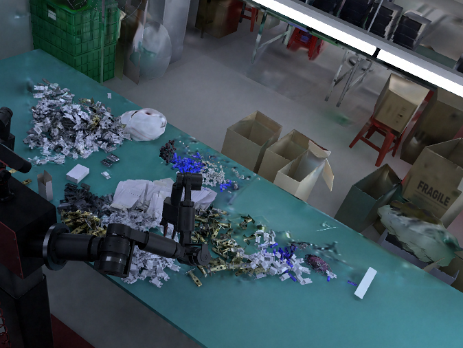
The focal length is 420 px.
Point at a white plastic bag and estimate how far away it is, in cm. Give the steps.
Location: (139, 128)
Endpoints: (122, 129), (166, 120)
Span in the image = sqrt((166 - 122)^2 + (129 - 120)^2) = 45 px
Physical span ≈ 28.5 cm
Distance = focal length * physical span / span in the image = 420 * 28.5 / 45 = 266.0 cm
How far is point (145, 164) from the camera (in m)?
2.545
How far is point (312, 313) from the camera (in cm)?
205.2
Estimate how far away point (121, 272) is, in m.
1.413
